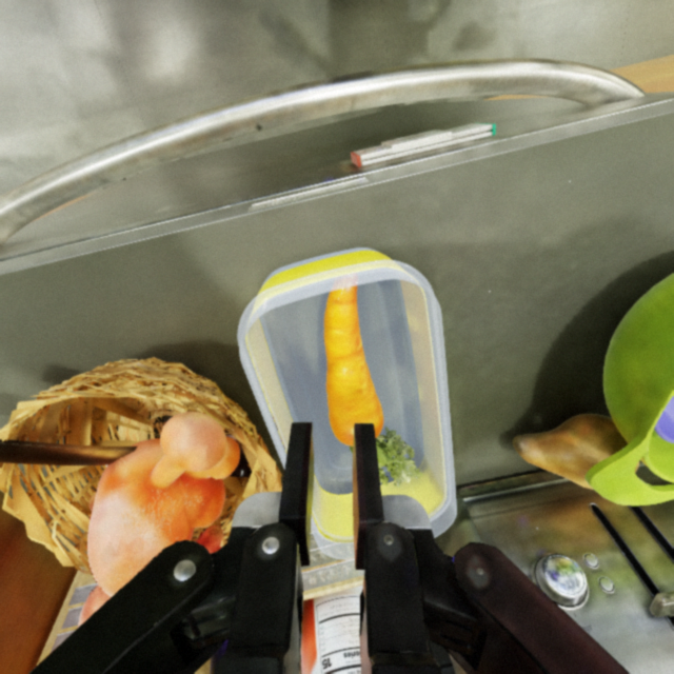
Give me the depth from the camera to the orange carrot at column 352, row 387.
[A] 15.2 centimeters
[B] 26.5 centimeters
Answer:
B
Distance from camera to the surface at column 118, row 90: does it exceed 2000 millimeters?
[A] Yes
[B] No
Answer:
B
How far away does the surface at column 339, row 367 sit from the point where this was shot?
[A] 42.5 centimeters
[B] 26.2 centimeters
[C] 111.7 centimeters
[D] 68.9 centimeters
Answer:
B
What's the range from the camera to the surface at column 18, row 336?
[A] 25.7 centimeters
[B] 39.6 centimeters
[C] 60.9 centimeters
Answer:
A
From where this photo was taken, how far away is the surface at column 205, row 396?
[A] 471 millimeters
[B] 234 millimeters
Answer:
B
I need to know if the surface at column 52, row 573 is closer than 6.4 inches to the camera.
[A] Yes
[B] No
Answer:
B
